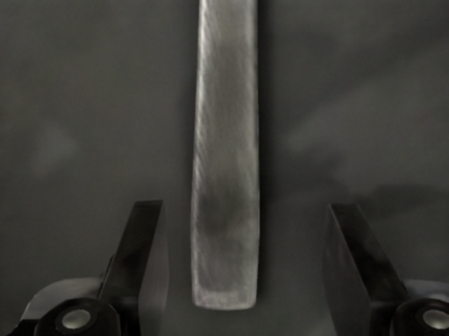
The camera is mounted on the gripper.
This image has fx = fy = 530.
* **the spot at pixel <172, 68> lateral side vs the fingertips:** Left
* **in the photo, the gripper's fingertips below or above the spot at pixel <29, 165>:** Below
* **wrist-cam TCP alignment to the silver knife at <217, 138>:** 0.6 centimetres to the left, 2.1 centimetres up
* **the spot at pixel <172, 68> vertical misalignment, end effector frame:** 3.6 centimetres up
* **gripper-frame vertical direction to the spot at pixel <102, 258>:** Down
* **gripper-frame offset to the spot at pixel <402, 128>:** 3.7 centimetres to the right, 2.1 centimetres up, 1.3 centimetres forward
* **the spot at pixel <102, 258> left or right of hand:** Left
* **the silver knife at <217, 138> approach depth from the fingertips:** 0.8 centimetres
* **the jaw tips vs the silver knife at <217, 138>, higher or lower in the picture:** Lower
